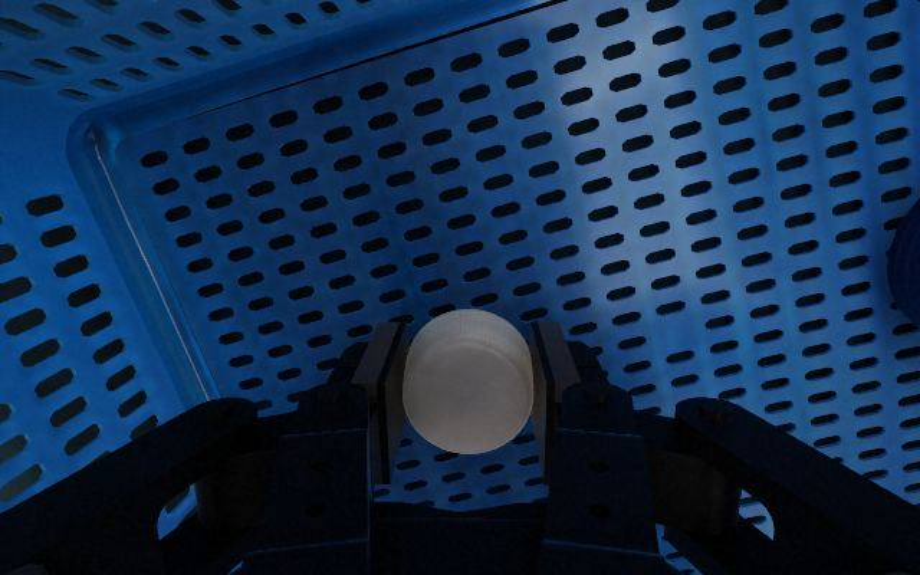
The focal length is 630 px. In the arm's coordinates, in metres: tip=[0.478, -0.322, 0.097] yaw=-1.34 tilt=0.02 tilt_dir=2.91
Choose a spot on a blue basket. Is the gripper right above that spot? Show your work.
Blue basket: pixel (148, 302)
Where the gripper would land: (470, 330)
Gap right in the image ~ -0.088 m
Gap up in the image ~ 0.008 m
Image right, in the arm's axes = (cos(yaw), sin(yaw)) = (cos(-1.34), sin(-1.34)) = (0.229, -0.973)
Image up, in the arm's axes = (-sin(yaw), cos(yaw)) = (0.973, 0.229)
Move = gap right * image right + gap up * image up = -0.088 * (0.229, -0.973) + 0.008 * (0.973, 0.229) = (-0.012, 0.087) m
Target = tip + move = (0.478, -0.322) + (-0.012, 0.087) = (0.466, -0.235) m
Length of the move = sqrt((-0.012)**2 + 0.087**2) = 0.088 m
Lined up (within 0.02 m)? 0.088 >= 0.02, so no
